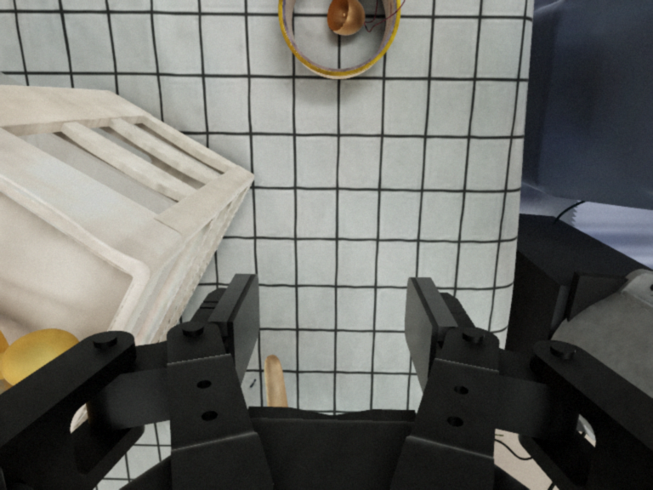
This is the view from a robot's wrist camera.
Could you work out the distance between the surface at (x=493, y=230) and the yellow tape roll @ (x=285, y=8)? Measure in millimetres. 262 mm
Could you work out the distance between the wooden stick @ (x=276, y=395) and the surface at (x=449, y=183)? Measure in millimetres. 241 mm
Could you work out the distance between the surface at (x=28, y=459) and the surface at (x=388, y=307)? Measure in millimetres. 404 mm
